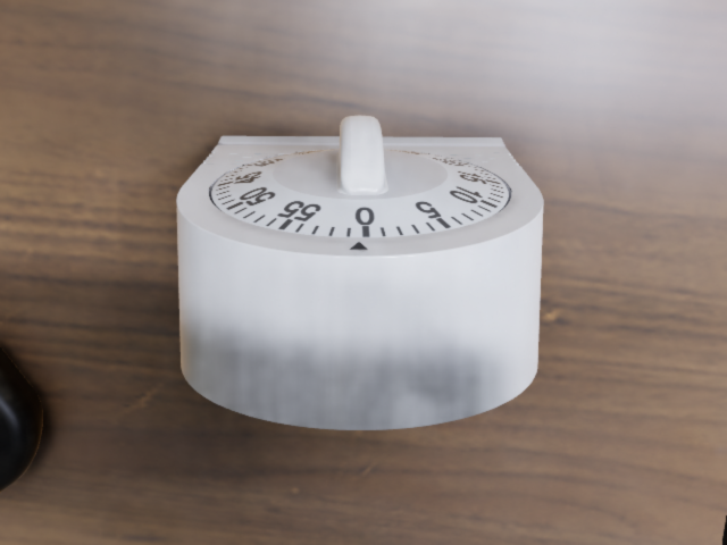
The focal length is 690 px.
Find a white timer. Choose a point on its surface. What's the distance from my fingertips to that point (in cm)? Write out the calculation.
Where the fingertips would meet: at (344, 497), depth ≈ 8.1 cm
White timer: at (369, 302), depth ≈ 11.5 cm
Forward = object depth - fingertip depth = 11.5 - 8.1 = 3.4 cm
Right of the fingertips ≈ 0.3 cm
Down from the fingertips ≈ -2.1 cm
Distance = sqrt(forward^2 + right^2 + down^2) = sqrt(3.4^2 + 0.3^2 + (-2.1)^2) = 4.0 cm
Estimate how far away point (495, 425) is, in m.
0.21
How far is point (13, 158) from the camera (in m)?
0.20
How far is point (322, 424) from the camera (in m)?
0.12
